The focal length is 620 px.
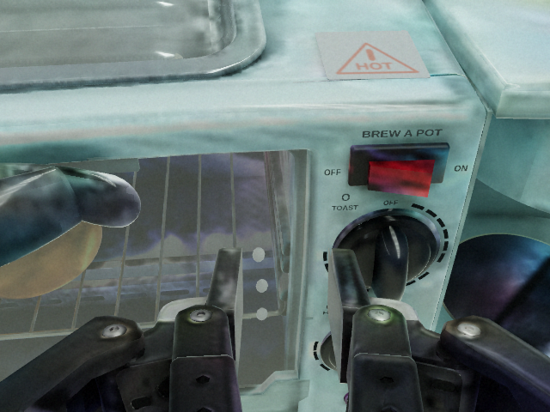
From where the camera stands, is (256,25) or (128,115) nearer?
(128,115)

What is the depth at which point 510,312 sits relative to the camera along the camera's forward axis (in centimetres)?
32.5

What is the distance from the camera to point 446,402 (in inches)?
5.25

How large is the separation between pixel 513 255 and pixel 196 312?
0.27 meters

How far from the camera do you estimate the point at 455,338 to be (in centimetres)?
13.1

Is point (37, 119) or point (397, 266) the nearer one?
point (37, 119)

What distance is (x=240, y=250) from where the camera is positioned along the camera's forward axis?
0.18 metres

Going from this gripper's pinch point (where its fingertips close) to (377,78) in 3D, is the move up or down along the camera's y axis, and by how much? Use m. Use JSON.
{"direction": "up", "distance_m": 0.061}

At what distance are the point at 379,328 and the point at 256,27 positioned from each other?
4.87 inches

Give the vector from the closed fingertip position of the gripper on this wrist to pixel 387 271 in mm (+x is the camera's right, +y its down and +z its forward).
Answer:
(35, 1, 23)

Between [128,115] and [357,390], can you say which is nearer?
[357,390]

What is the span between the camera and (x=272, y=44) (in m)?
0.21

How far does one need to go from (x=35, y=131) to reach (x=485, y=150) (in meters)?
0.17

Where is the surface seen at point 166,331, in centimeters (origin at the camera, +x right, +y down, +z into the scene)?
(-2.5, 2.9, 14.3)

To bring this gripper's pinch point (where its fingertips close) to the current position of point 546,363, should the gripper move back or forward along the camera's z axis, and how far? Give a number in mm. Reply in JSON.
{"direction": "back", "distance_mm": 64}

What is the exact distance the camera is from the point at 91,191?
0.598ft

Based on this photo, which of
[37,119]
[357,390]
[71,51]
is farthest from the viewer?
[71,51]

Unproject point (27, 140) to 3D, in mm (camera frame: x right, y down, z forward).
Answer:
(-72, -19, 181)

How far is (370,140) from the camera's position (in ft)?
0.63

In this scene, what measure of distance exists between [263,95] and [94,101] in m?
0.05

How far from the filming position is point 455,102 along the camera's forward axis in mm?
187

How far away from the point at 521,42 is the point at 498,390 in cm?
11.9

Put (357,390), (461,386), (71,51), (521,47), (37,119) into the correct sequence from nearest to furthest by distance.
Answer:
1. (357,390)
2. (461,386)
3. (37,119)
4. (521,47)
5. (71,51)

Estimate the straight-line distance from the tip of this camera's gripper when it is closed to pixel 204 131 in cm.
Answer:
4.9

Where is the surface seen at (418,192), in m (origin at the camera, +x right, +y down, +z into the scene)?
(0.045, -0.004, 0.196)

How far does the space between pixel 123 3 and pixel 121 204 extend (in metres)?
0.10

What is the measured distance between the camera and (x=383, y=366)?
114 millimetres
